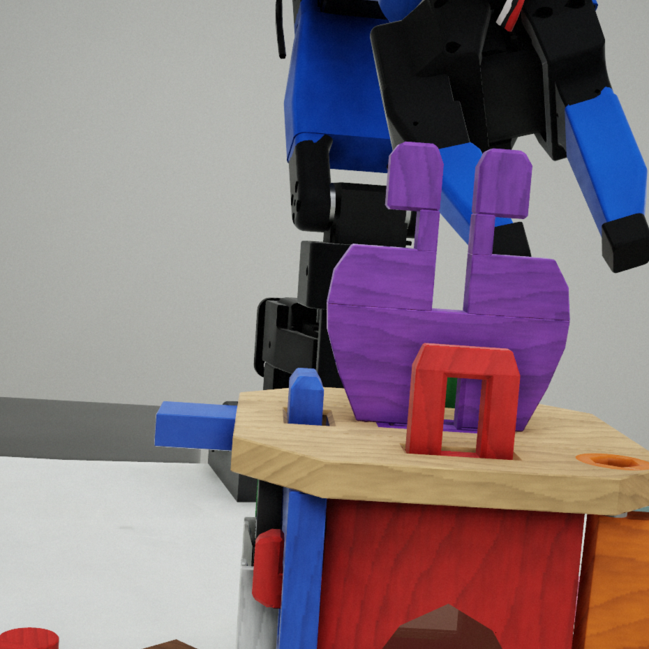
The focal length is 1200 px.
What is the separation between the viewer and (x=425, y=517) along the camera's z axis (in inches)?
9.04

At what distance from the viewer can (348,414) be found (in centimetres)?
26.5

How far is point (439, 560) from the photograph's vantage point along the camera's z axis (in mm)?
230

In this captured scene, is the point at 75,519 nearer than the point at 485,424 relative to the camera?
No

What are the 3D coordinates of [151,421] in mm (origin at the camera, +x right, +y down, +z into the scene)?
(-149, 83, 1032)

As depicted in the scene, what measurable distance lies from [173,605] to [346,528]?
183mm

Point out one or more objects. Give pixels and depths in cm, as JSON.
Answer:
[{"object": "wooden octagonal panel", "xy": [609, 465], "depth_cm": 22.9}, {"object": "purple plate", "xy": [534, 323], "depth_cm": 25.5}]

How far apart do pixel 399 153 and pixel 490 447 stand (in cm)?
6.5

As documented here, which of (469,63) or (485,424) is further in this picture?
(469,63)

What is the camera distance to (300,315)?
0.58 metres

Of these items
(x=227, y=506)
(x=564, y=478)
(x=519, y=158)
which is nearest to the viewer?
(x=564, y=478)

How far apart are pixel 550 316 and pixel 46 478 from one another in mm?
355

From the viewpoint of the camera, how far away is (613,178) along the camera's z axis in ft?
1.07

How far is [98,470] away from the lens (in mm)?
579

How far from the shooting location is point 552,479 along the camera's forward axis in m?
0.22

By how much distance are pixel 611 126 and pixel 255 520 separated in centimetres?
15.2

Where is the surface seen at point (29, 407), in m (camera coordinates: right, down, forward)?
(-0.259, 0.073, 1.055)

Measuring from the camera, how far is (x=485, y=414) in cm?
22.9
